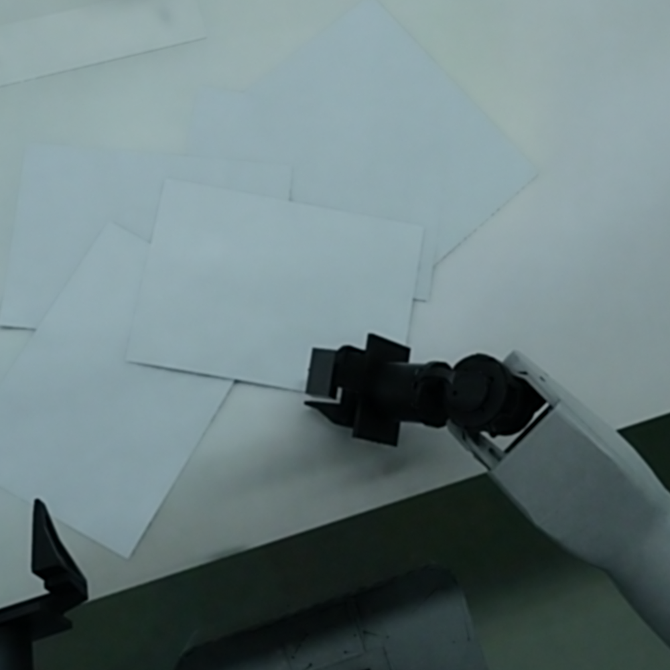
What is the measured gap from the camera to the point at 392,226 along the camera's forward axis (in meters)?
0.880

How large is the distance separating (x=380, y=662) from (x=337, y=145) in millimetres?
861

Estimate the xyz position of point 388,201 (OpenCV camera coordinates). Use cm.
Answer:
(6.2, -15.4, 88.7)

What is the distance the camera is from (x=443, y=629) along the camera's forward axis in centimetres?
129.5

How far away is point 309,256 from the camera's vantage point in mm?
866

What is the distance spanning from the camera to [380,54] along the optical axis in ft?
3.014

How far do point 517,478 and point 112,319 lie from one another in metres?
0.461

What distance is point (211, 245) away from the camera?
0.858 meters

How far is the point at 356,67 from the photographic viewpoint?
914mm

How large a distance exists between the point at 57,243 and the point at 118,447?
0.768 ft

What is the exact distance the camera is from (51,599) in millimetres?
624

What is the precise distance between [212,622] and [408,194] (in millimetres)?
937

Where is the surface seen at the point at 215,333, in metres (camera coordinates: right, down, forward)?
(-0.130, -0.001, 0.842)

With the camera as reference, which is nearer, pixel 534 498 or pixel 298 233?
pixel 534 498

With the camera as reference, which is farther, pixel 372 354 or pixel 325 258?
pixel 325 258

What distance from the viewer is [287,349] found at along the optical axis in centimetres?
84.7

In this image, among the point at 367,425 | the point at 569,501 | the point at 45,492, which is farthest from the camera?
the point at 45,492
